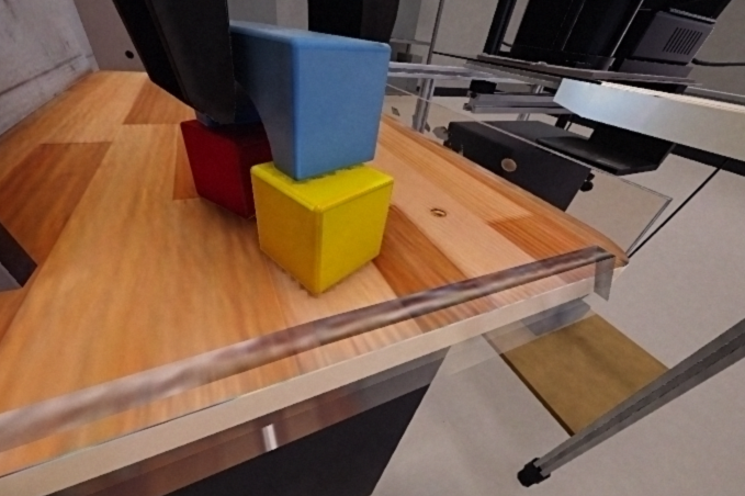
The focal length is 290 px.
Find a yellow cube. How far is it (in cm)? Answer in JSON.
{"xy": [318, 212], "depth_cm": 6.5}
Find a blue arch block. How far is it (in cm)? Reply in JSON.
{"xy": [342, 103], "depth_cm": 6.9}
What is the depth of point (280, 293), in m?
0.083
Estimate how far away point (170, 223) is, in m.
0.104
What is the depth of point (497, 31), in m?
0.487
